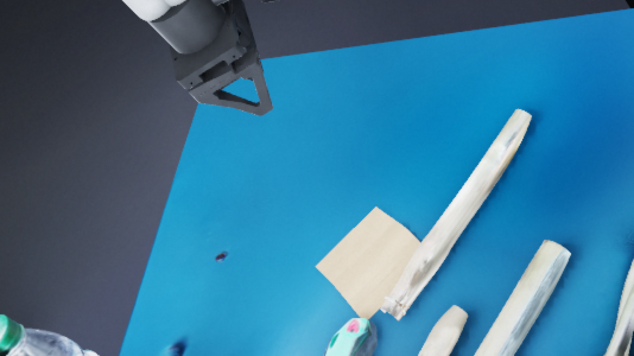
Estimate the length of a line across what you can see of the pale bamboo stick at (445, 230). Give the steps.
Real size ≈ 22.3 cm
Opposite edges: (390, 313), (526, 112)
Size in pixels = √((526 - 390)² + (313 - 112)²) = 243 px
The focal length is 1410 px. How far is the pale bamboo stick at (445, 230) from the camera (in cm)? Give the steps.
Distance = focal length × real size / size in pixels = 1410 × 22.3 / 243 = 129.4 cm
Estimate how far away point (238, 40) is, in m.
1.213
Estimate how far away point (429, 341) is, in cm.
117.9
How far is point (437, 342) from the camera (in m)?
1.175
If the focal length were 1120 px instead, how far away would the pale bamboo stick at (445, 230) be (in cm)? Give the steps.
Distance = focal length × real size / size in pixels = 1120 × 22.3 / 243 = 102.8 cm
